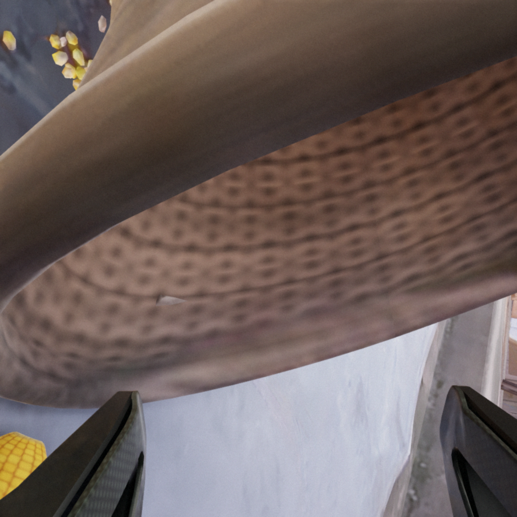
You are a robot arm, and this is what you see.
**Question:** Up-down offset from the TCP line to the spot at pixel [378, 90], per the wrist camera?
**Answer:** up: 2.4 in

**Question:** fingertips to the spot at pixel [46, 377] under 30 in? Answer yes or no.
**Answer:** yes

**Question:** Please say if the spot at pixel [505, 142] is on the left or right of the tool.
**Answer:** right

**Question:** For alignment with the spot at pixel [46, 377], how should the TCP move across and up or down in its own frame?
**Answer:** left: 5.6 in, down: 5.7 in

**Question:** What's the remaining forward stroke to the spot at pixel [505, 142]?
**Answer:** 14.3 in

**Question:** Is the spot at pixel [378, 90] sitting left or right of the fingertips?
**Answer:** right

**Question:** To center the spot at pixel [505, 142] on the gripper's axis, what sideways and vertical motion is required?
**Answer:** right: 8.1 in, down: 1.9 in

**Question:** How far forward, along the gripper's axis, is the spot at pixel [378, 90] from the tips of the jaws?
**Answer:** 1.0 in

